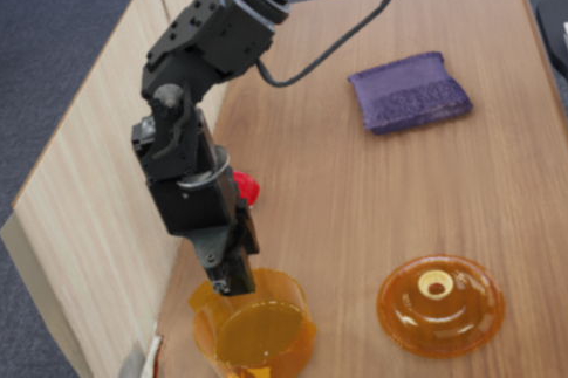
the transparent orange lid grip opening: 8.9 cm.
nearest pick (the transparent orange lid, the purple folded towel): The transparent orange lid.
